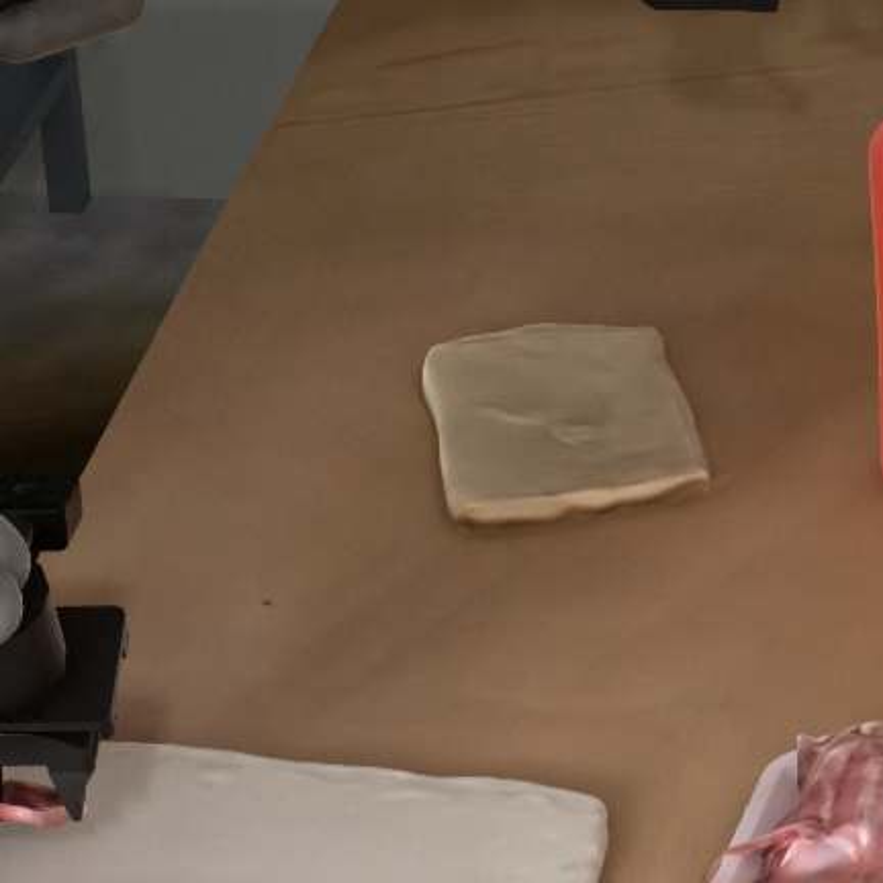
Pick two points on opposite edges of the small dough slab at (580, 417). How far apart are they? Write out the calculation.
Real span ≈ 13.4 cm
Edge pixels: (439, 443), (686, 398)
Span in pixels = √((686 - 439)² + (443 - 398)²) = 251 px
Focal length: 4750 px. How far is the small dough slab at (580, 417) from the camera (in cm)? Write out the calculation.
Distance = focal length × real span / span in pixels = 4750 × 13.4 / 251 = 253.6 cm
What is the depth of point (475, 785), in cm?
216.9
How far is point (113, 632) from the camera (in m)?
2.049
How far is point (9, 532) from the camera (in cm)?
200.1
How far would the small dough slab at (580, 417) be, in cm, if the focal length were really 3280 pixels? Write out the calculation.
Distance = focal length × real span / span in pixels = 3280 × 13.4 / 251 = 175.1 cm
